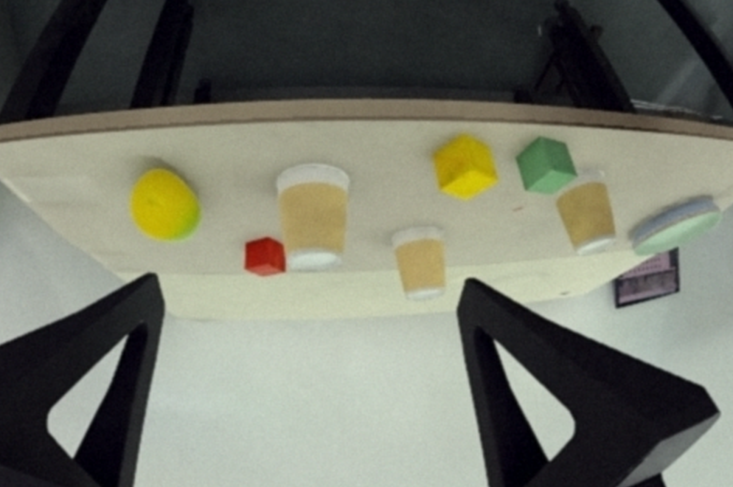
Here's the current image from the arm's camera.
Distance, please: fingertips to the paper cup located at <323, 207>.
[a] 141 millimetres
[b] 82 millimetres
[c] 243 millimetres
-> c
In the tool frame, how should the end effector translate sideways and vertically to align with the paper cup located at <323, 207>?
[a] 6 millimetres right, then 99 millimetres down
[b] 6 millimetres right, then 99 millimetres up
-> a
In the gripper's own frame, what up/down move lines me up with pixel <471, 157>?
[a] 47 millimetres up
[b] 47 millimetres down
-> b
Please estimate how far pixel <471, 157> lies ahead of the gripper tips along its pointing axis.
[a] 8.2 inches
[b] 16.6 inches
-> a
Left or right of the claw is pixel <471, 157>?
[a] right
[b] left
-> a
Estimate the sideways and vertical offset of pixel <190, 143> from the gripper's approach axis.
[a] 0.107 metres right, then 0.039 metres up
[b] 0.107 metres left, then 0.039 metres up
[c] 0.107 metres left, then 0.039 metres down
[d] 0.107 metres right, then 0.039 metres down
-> c
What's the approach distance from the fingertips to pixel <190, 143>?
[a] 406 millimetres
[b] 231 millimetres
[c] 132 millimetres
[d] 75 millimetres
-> b
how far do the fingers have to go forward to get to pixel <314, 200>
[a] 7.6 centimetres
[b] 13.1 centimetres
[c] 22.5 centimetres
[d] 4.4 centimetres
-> c
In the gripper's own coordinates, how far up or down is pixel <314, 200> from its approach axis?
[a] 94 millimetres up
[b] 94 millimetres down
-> b
